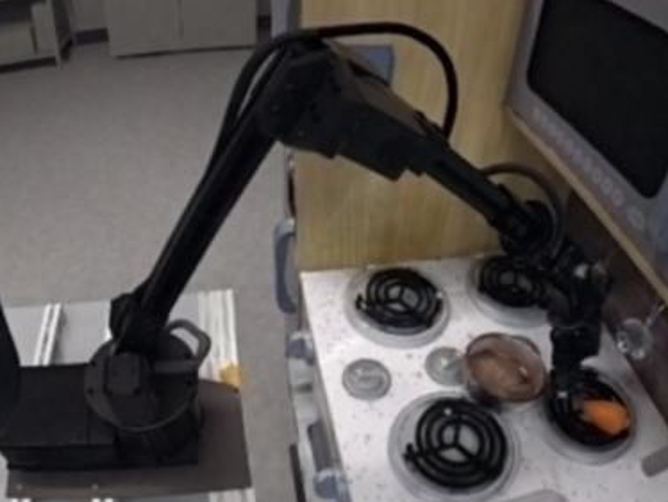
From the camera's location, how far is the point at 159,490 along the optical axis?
406mm

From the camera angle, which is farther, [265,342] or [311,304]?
[265,342]

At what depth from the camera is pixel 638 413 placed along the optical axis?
1.689 feet

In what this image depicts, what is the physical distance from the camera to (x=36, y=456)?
37.7cm

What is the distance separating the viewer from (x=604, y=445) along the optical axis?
0.47m

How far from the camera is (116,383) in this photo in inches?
13.20

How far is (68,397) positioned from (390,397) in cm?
32.5

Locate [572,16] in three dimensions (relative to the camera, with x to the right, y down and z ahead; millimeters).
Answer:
(222, -219, 411)

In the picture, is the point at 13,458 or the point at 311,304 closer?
the point at 13,458

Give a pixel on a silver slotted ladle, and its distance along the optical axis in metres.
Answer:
[626, 334], 0.552 metres

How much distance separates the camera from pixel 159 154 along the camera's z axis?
200.8cm

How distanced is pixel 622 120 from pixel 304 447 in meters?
0.52

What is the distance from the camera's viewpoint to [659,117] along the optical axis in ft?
1.08

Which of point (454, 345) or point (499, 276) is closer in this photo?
point (454, 345)

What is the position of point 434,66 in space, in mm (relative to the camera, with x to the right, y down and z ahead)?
(105, -194, 510)

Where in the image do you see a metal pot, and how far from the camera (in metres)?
(517, 376), 0.550 metres

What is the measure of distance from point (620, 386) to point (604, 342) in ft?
0.27

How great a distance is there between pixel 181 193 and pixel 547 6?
5.142ft

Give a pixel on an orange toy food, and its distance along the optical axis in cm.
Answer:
(606, 420), 46.4 cm

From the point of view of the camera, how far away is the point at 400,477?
45.5cm
